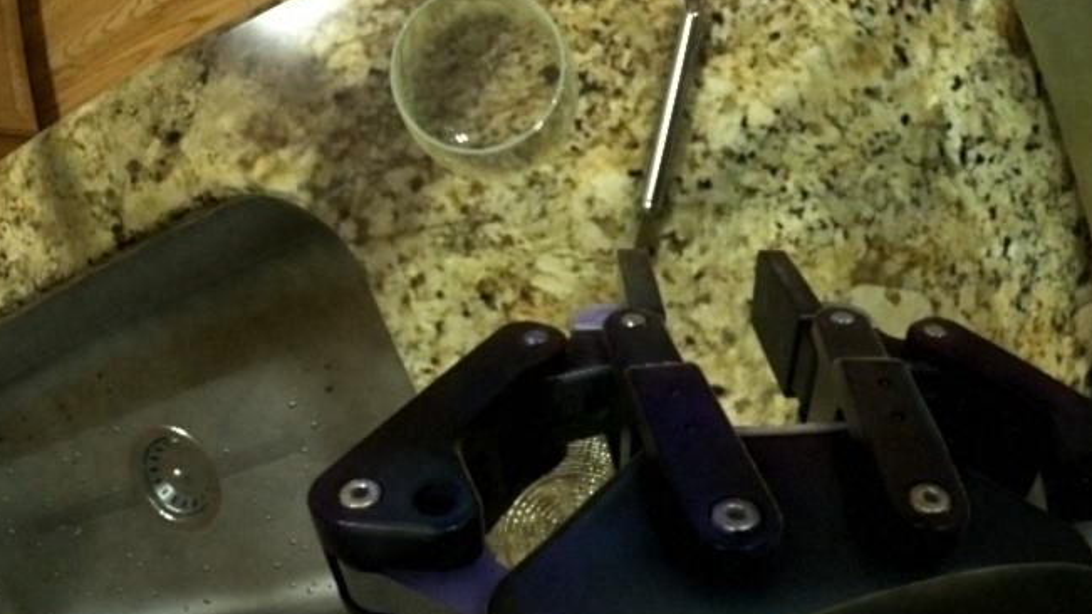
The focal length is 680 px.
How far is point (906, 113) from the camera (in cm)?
37.1
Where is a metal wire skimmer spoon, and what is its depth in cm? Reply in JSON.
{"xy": [676, 76], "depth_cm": 34.4}
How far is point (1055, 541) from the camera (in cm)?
7.5
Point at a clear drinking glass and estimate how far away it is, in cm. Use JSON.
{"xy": [509, 88], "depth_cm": 34.8}
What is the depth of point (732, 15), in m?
0.358
